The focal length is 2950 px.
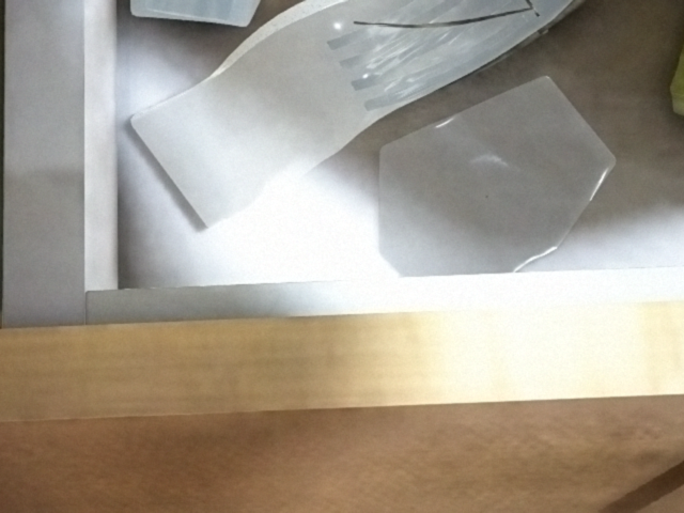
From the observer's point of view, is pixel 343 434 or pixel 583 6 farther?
pixel 583 6

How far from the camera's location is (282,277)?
63.6cm

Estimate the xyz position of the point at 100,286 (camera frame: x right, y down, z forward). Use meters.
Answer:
(-0.050, 0.006, 0.608)

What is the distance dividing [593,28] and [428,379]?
0.136 meters

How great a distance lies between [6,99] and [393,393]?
0.110 metres

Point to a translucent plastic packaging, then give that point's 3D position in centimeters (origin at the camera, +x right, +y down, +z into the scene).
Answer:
(227, 117), at (-2.5, -3.0, 63.4)

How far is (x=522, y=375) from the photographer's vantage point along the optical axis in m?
0.541

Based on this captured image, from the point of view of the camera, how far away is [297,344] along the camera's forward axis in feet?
1.789

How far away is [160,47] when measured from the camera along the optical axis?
654 mm

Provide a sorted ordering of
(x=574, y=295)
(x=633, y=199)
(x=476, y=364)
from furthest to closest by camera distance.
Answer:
(x=633, y=199) > (x=574, y=295) > (x=476, y=364)

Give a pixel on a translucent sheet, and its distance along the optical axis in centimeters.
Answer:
(541, 160), 63.8 centimeters

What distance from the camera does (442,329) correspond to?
545 mm

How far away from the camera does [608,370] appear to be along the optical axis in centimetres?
54.1

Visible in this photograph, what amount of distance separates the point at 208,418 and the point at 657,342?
0.276ft

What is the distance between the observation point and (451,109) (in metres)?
0.646

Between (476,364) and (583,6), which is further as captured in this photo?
(583,6)

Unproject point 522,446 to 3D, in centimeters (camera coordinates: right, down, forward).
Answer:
(3.5, 3.7, 57.4)

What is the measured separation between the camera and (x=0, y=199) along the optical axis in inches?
24.06

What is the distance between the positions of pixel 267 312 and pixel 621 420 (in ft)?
0.242
